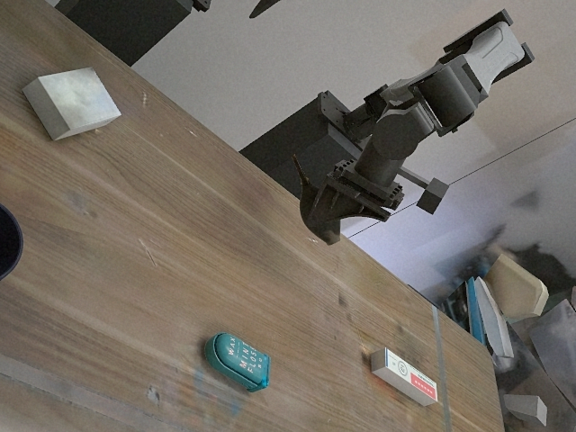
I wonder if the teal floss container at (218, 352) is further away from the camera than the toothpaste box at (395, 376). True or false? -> false
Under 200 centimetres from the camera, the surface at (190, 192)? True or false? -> true
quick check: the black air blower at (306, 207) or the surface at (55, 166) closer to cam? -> The surface at (55, 166) is nearer the lens.
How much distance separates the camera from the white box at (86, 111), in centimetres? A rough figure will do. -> Close to 78 centimetres.
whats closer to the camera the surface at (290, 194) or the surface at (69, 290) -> The surface at (69, 290).
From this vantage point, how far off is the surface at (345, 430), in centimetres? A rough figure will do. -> The depth is 93 centimetres.
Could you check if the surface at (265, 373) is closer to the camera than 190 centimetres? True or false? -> true
